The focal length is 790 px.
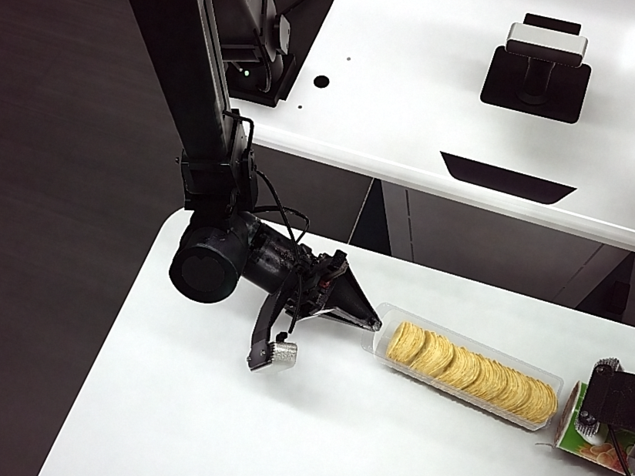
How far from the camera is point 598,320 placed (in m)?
0.85

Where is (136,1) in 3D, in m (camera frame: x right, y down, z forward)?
(-0.125, -0.163, 0.547)

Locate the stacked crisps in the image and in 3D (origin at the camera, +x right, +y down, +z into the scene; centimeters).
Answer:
(490, 377), at (17.1, 13.8, 77.7)

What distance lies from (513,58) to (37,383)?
112.0 cm

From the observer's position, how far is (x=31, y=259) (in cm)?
168.9

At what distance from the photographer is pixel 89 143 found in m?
1.83

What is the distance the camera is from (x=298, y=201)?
172.2 cm

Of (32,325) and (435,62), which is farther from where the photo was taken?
(32,325)

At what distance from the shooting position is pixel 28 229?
67.88 inches

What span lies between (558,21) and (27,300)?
1243mm

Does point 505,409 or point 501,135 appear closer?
point 505,409

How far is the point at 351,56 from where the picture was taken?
0.94 m

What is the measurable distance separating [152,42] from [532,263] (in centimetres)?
77.1

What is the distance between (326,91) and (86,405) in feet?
1.44

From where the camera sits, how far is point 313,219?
169.9cm

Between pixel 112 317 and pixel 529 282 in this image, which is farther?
pixel 112 317

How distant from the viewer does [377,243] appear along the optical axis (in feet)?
4.95

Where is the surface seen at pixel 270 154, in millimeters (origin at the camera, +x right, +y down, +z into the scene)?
(-107, -188, 1785)
